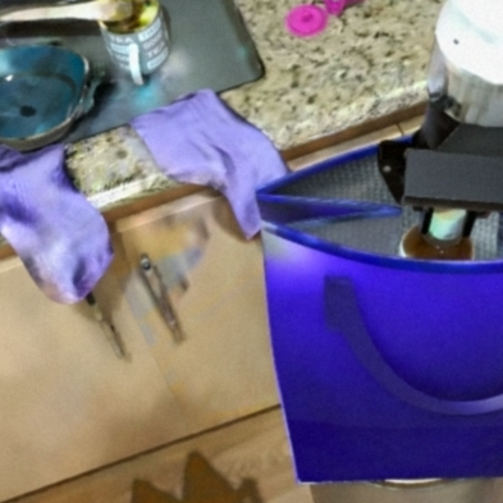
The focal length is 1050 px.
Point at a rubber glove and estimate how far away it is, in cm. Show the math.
Position in the image: (59, 236)
Endpoints: (6, 239), (84, 197)
Size in pixels = √((84 − 6)² + (239 − 197)²) = 89 px
Actual size ≈ 9.7 cm
Distance = focal length × actual size / size in pixels = 1050 × 9.7 / 89 = 114.4 cm
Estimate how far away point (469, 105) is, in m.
0.708
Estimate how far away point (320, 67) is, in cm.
122.1
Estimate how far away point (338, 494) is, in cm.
130.2
